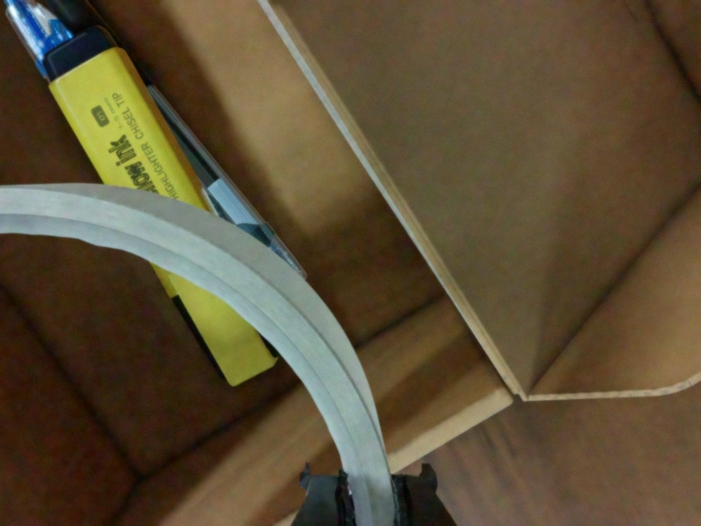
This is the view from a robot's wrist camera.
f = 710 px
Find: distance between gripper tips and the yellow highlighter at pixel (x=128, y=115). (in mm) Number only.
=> 159
